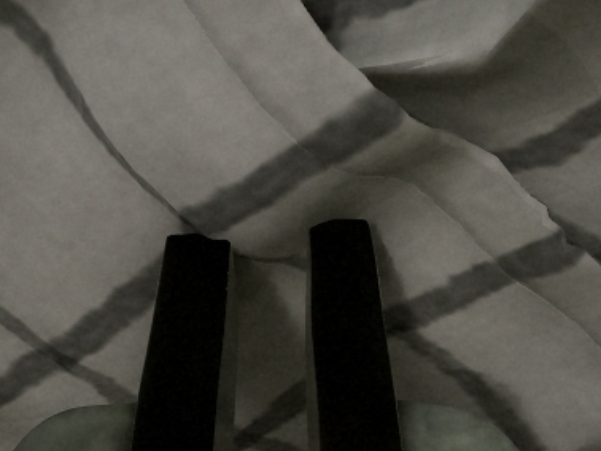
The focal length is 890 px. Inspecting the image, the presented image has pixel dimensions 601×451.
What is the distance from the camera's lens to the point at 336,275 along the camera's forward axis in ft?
0.307

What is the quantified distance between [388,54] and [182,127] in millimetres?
21

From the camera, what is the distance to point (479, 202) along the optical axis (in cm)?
10.0

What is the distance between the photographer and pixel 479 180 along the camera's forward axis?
0.099 metres

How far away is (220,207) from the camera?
93 millimetres

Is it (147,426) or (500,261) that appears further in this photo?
(500,261)

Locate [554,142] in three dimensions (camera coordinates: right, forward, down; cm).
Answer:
(2.7, 9.6, -0.9)

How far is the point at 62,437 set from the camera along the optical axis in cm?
8.0

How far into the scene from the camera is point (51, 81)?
91 mm

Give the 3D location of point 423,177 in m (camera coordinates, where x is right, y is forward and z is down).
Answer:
(0.014, 0.099, -0.005)

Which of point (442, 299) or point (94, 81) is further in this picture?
point (442, 299)

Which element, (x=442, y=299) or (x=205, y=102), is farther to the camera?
(x=442, y=299)

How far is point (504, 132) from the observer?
96 millimetres

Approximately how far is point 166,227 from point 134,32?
2.3cm

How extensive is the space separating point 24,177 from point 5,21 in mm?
17

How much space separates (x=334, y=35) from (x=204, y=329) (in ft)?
0.107

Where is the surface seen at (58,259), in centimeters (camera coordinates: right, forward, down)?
(-2.8, 10.3, 0.4)

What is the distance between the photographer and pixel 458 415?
8.3 cm

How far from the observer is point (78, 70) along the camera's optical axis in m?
0.088

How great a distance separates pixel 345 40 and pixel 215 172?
1.9 centimetres
